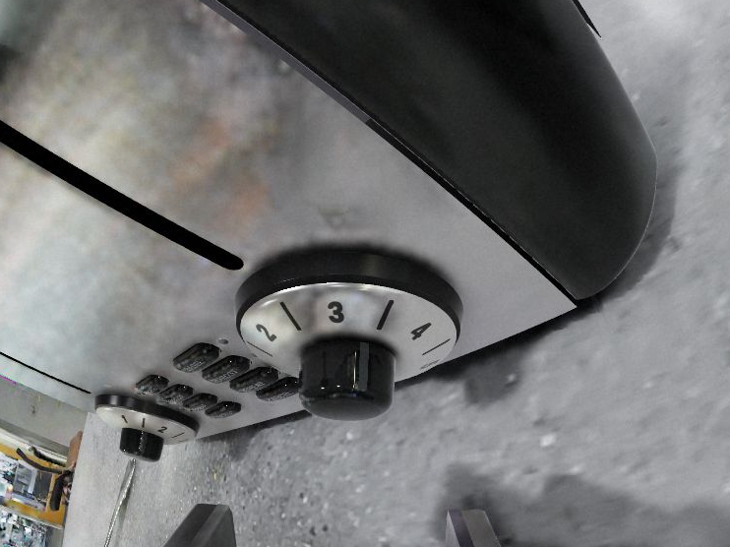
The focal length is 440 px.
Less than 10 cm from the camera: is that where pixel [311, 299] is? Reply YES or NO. YES
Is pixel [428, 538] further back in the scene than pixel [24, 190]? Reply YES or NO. YES
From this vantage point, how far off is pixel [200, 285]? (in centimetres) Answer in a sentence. From the lens, pixel [200, 285] is about 9 cm away.
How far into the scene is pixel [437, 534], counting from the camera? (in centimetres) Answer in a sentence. Seen from the camera, pixel [437, 534] lies at a depth of 11 cm.
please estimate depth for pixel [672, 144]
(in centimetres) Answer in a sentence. From the viewpoint of this photo, pixel [672, 144] is 10 cm away.
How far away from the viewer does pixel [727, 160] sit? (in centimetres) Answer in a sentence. Pixel [727, 160] appears at a camera distance of 9 cm.
